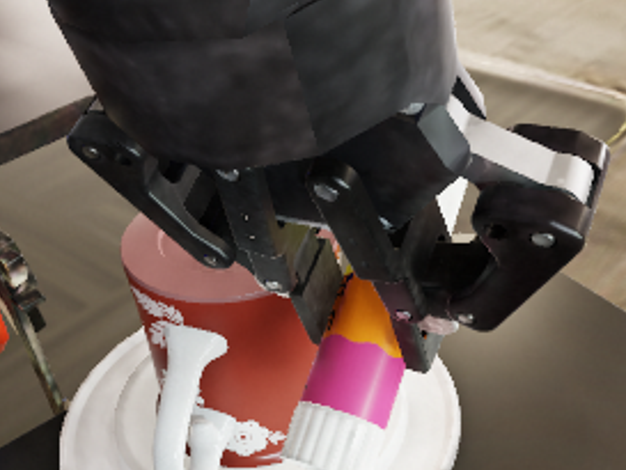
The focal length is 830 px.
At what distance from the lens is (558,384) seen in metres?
0.409

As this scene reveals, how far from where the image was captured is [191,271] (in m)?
0.322

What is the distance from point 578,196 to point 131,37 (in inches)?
3.78

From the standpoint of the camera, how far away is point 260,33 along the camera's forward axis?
13.2 cm

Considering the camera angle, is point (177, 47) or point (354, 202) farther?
point (354, 202)

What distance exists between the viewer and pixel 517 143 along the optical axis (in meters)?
0.179

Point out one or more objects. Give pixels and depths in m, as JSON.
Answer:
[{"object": "glue stick", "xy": [338, 423], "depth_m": 0.247}]

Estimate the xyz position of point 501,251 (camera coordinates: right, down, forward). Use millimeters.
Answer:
(42, 4, 183)

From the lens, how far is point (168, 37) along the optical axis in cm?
13.2

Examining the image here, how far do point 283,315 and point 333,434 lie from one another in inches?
3.21

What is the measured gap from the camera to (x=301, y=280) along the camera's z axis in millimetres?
251

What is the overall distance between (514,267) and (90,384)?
11.55 inches

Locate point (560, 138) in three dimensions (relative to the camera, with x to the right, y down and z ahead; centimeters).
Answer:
(5.4, -2.1, 18.2)

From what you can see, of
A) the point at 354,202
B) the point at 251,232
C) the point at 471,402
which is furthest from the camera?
the point at 471,402

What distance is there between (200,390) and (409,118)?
20.5cm

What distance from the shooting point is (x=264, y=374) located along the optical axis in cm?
33.3

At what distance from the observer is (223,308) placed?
0.310 meters

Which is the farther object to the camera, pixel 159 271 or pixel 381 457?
pixel 381 457
